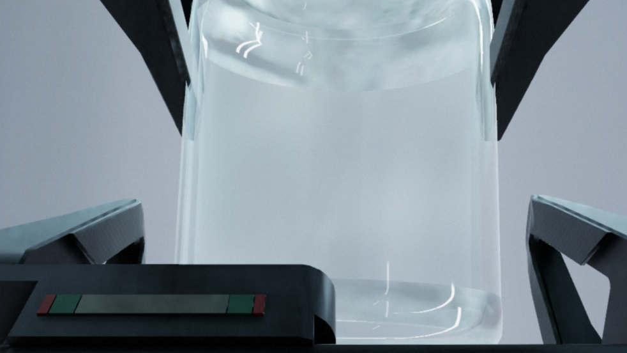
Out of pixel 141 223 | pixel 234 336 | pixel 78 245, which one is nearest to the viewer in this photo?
pixel 234 336

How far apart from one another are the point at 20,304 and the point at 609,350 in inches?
3.53

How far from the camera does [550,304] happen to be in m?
0.204

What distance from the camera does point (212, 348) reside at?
124mm

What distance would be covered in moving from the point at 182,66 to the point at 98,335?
0.093 metres

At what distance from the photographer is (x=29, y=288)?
0.455ft

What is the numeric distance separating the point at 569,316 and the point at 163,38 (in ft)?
0.366

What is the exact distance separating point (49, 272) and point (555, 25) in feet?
0.386

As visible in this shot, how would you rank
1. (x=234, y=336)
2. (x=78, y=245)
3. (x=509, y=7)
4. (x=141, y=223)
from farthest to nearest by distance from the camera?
(x=141, y=223), (x=509, y=7), (x=78, y=245), (x=234, y=336)

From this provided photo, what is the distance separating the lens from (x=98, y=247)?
0.177 metres

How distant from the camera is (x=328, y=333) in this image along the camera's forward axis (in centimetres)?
13.2

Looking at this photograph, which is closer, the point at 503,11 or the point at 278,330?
the point at 278,330

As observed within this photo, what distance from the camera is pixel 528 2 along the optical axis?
18.6 cm

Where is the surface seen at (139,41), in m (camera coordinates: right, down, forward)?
(-0.039, -0.030, 0.198)

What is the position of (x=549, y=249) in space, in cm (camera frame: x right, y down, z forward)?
(5.7, 1.8, 21.3)

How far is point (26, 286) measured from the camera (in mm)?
138

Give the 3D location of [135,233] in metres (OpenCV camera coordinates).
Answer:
(-0.041, 0.013, 0.205)

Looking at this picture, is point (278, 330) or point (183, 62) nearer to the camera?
point (278, 330)

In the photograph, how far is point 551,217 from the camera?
19.3 cm

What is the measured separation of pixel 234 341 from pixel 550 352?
0.146 ft

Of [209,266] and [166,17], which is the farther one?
[166,17]

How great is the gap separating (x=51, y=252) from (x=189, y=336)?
0.149 feet

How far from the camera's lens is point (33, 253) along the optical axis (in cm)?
15.0
